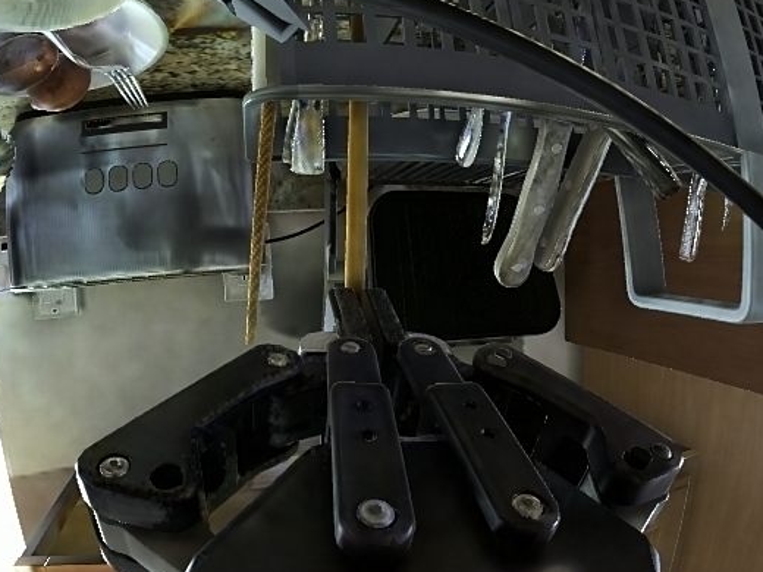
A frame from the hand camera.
How far is the utensil @ (571, 194) from me, looking through this camera? Use inches.
9.7
Should the TCP slide left or right to align with the silver utensil @ (690, 231)?
right
Looking at the image, how far left or right of the fingertips is the utensil @ (571, 194)? Use inches.
5.4 right
How much reach is still needed along the approach axis to get level with the silver utensil @ (690, 231)? Use inches.
4.6
